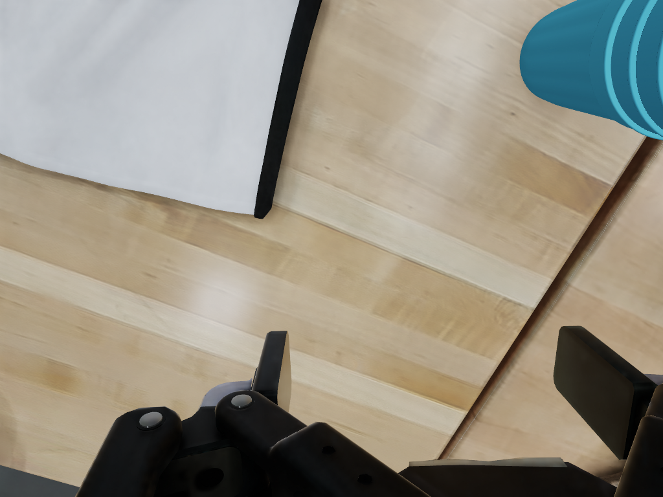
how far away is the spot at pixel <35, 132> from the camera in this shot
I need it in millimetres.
295
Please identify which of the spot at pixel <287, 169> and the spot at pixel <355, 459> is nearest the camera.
spot at pixel <355, 459>
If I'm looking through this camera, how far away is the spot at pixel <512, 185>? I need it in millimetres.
330
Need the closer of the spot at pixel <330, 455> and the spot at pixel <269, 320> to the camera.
spot at pixel <330, 455>
